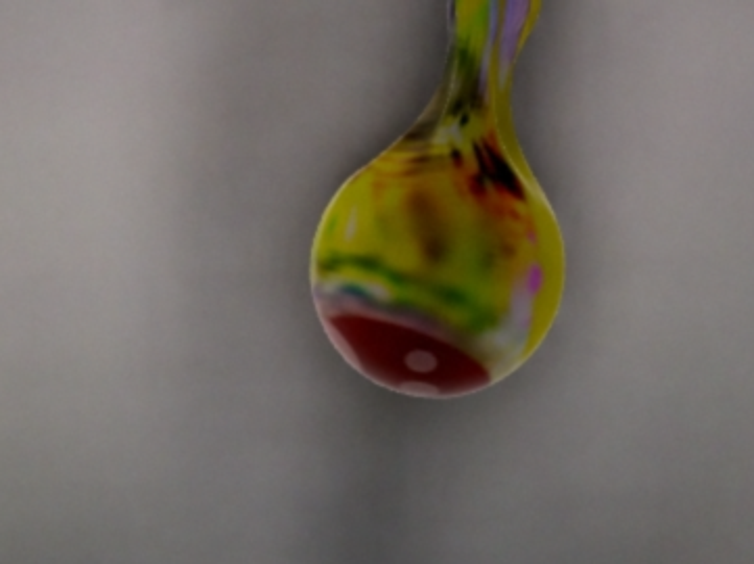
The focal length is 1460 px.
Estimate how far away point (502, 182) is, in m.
0.14
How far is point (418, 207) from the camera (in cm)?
13.9
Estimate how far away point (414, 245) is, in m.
0.14
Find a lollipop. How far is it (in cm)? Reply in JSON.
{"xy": [422, 224], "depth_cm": 13.8}
